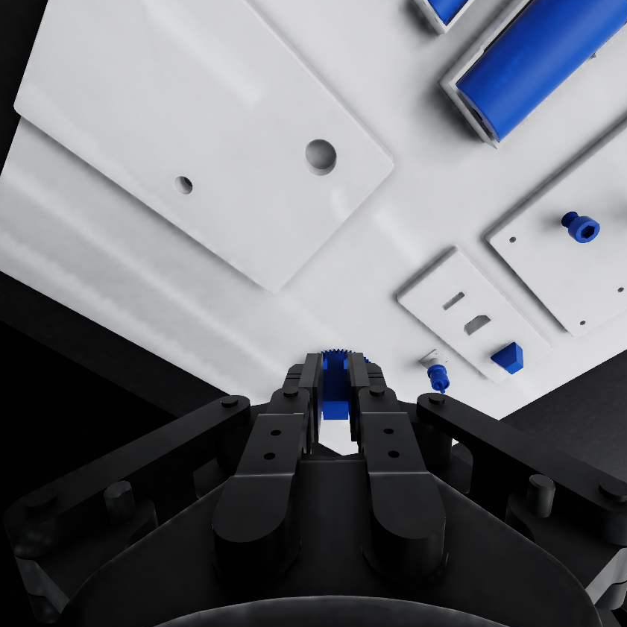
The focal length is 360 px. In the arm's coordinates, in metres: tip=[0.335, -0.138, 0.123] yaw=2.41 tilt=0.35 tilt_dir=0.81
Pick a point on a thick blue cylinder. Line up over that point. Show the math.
Thick blue cylinder: pixel (502, 75)
Going straight down, the gripper lands at: (336, 272)
Gap right in the picture ≈ 0.069 m
Gap up in the picture ≈ 0.105 m
Picture right, in the arm's axes = (cos(yaw), sin(yaw)) = (cos(2.41), sin(2.41)) = (-0.744, 0.668)
Picture up, in the arm's axes = (-sin(yaw), cos(yaw)) = (-0.668, -0.744)
Move = gap right · picture right + gap up · picture up = 0.069 · (-0.744, 0.668) + 0.105 · (-0.668, -0.744) = (-0.121, -0.032) m
New position = tip + move = (0.335, -0.138) + (-0.121, -0.032) = (0.214, -0.170) m
Length of the move = √((-0.121)² + (-0.032)²) = 0.125 m
Already lined up (within 0.02 m)? 0.125 ≥ 0.02, so no
